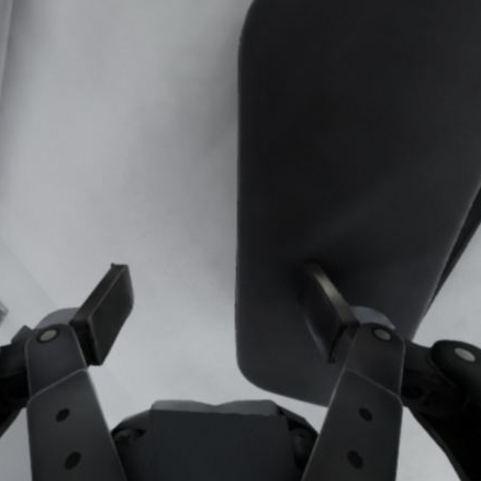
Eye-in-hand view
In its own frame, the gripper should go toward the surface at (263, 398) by six centimetres to the right and twenty-three centimetres down.
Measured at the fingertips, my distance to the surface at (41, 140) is twenty-nine centimetres.
